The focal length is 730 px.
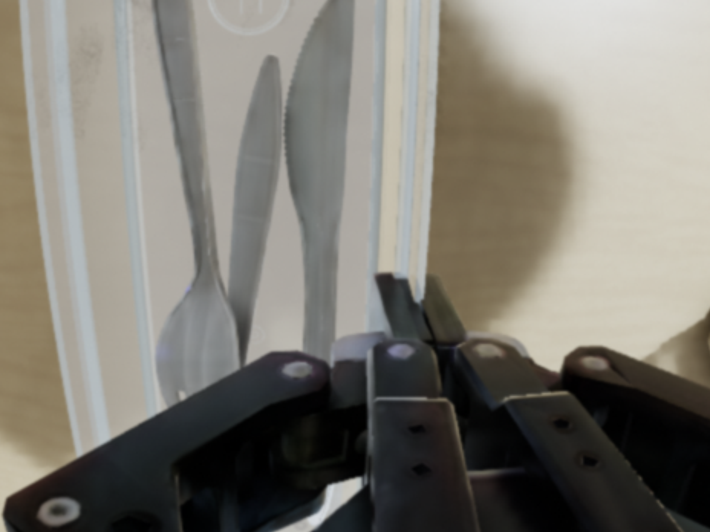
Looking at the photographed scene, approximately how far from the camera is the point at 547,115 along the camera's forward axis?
10.33 inches

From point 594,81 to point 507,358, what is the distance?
17.0 centimetres

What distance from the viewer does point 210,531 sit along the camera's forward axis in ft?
0.345

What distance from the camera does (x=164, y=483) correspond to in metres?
0.088

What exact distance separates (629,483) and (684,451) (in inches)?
1.23

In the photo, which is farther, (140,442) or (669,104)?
(669,104)

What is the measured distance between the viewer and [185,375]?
0.626 ft

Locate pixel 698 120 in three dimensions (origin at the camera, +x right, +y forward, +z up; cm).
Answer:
(13.6, 26.3, 5.6)

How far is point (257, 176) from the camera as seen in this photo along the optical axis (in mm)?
181

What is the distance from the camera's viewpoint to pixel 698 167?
0.887ft

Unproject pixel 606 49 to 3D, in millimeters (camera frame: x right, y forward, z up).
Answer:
(94, 252, 79)

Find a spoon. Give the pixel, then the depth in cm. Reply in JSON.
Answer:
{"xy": [253, 234], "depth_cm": 18.6}

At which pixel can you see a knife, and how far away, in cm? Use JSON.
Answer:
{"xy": [311, 77], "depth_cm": 17.4}

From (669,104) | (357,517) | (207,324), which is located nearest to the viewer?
(357,517)

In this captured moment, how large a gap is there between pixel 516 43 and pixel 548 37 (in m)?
0.012

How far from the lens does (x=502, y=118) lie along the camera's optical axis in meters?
0.263

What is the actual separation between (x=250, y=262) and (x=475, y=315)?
133 mm

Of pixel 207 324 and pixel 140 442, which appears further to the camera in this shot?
pixel 207 324

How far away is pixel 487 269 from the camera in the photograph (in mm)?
287
